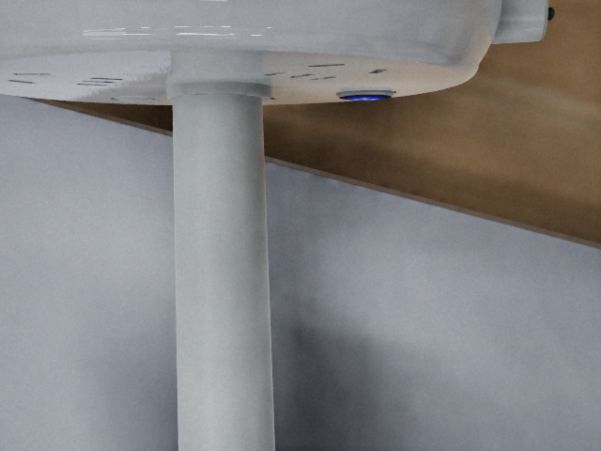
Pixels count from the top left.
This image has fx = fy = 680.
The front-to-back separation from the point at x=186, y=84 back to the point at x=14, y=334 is 6.4cm.
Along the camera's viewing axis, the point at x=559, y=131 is 20.8cm out.
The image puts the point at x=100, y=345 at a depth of 20.7cm.
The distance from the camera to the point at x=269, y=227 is 19.8cm.
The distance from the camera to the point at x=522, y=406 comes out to 19.9cm.
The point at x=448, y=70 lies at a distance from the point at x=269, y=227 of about 8.3cm.
